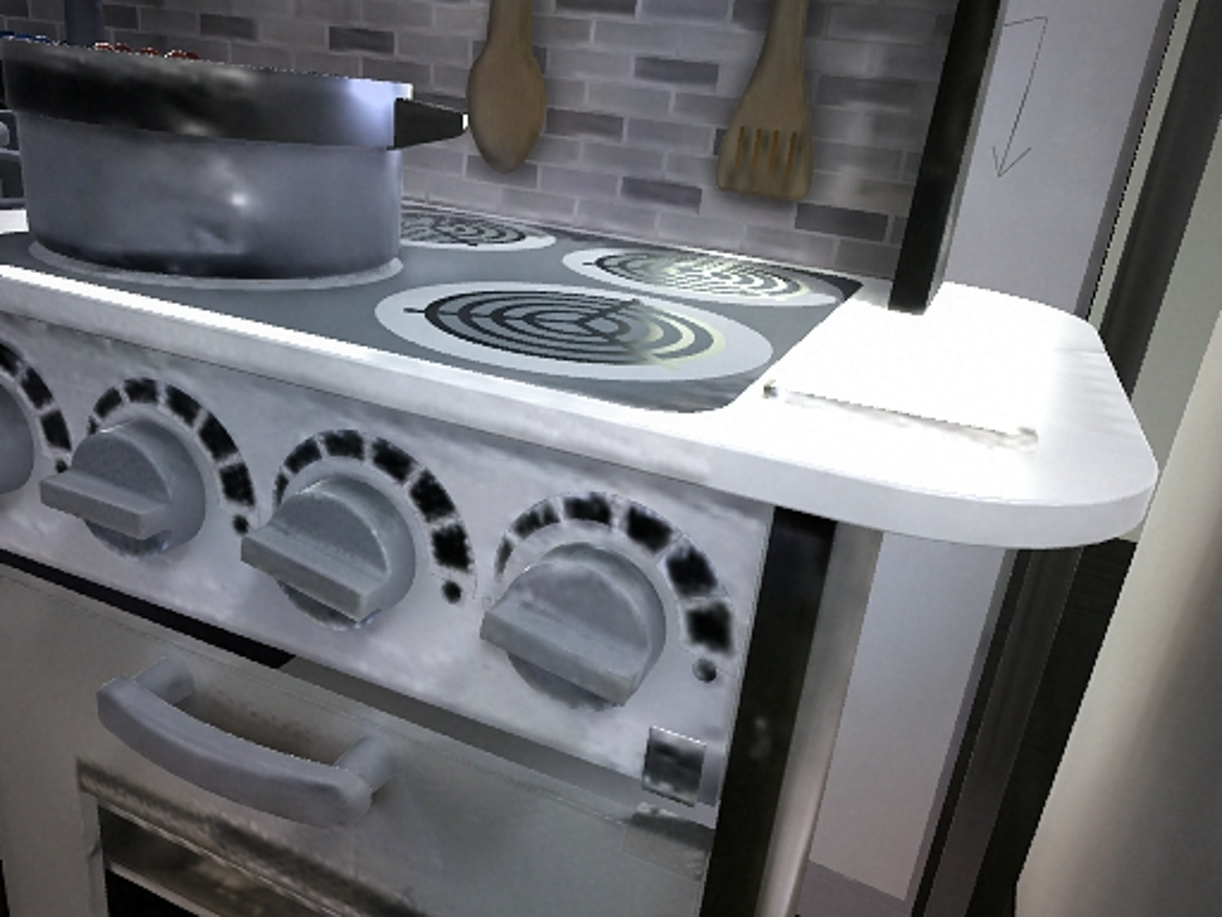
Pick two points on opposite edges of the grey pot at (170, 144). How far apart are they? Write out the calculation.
Actual size ≈ 6.0 cm
Edge pixels: (212, 277), (236, 64)
Apparent size = sqrt((236 - 212)^2 + (277 - 64)^2) = 214 px
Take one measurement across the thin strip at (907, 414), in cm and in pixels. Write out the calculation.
Actual size ≈ 6.2 cm
Edge pixels: (763, 386), (1038, 441)
Apparent size = sqrt((1038 - 763)^2 + (441 - 386)^2) = 280 px
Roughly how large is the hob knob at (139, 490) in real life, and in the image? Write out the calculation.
Actual size ≈ 4.1 cm
Edge pixels: (76, 447), (197, 530)
Apparent size = sqrt((197 - 76)^2 + (530 - 447)^2) = 147 px
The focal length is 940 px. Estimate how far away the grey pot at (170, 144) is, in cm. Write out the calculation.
Depth = focal length * actual size / apparent size = 940 * 6.0 / 214 = 26.4 cm
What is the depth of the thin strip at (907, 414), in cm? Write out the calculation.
Depth = focal length * actual size / apparent size = 940 * 6.2 / 280 = 20.8 cm
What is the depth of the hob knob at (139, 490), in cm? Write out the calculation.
Depth = focal length * actual size / apparent size = 940 * 4.1 / 147 = 26.2 cm
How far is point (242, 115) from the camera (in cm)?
26.4
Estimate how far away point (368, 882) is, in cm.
30.2
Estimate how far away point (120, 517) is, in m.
0.257
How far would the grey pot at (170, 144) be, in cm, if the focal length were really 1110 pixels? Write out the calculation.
Depth = focal length * actual size / apparent size = 1110 * 6.0 / 214 = 31.1 cm
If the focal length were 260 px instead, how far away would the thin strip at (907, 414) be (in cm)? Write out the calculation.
Depth = focal length * actual size / apparent size = 260 * 6.2 / 280 = 5.8 cm
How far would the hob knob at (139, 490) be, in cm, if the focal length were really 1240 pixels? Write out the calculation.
Depth = focal length * actual size / apparent size = 1240 * 4.1 / 147 = 34.6 cm
